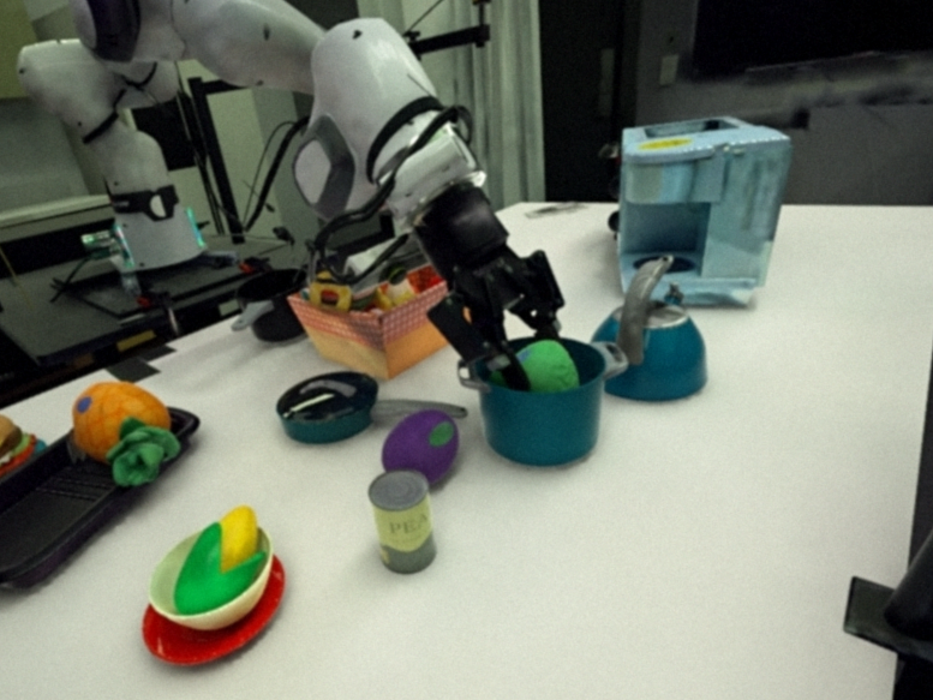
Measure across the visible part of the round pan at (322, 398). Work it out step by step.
Physical size ≈ 11.0 cm
Opposite edges: (278, 407), (378, 387)
Apparent size = √((378 − 278)² + (407 − 387)²) = 102 px
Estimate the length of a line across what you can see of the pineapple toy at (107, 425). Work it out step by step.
Physical size ≈ 11.6 cm
Opposite edges: (72, 409), (174, 456)
Apparent size = √((174 − 72)² + (456 − 409)²) = 112 px
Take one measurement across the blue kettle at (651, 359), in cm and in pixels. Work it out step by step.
Physical size ≈ 11.7 cm
Opposite edges: (626, 293), (667, 400)
Apparent size = √((667 − 626)² + (400 − 293)²) = 115 px
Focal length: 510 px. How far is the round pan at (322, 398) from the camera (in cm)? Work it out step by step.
Depth = focal length × physical size ÷ apparent size = 510 × 11.0 ÷ 102 = 55.0 cm
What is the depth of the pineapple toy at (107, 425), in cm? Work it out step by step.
Depth = focal length × physical size ÷ apparent size = 510 × 11.6 ÷ 112 = 52.8 cm
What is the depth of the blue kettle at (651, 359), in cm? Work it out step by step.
Depth = focal length × physical size ÷ apparent size = 510 × 11.7 ÷ 115 = 51.9 cm
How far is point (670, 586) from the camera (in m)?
0.34
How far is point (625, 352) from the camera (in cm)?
51.4
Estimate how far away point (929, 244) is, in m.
0.81
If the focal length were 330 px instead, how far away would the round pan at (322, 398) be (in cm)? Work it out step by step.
Depth = focal length × physical size ÷ apparent size = 330 × 11.0 ÷ 102 = 35.6 cm
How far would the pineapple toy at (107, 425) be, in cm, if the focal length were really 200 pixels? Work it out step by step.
Depth = focal length × physical size ÷ apparent size = 200 × 11.6 ÷ 112 = 20.7 cm
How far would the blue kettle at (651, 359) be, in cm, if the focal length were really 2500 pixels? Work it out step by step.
Depth = focal length × physical size ÷ apparent size = 2500 × 11.7 ÷ 115 = 254.3 cm
